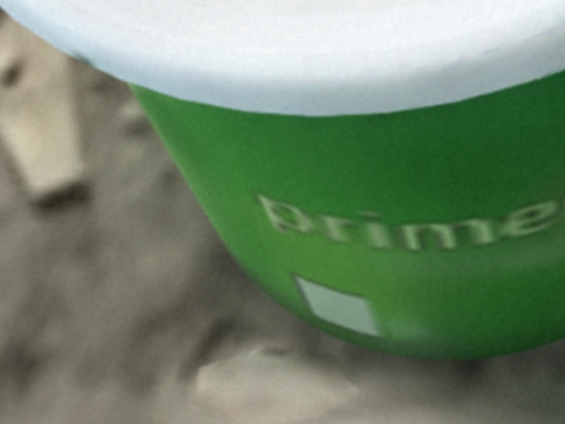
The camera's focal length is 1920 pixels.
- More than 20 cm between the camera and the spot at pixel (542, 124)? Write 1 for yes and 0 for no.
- 1
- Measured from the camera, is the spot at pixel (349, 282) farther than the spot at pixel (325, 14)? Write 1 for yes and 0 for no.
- 1
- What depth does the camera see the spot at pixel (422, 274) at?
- around 49.1 cm
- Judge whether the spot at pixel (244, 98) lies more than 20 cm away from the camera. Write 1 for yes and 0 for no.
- 1
